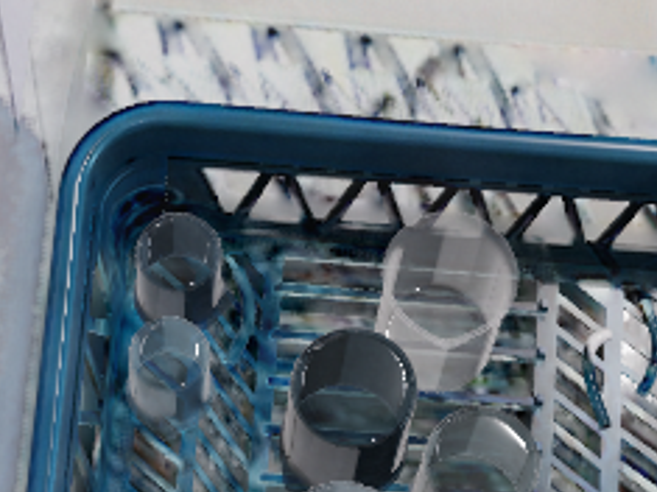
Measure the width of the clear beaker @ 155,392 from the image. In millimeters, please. roughly 31 mm
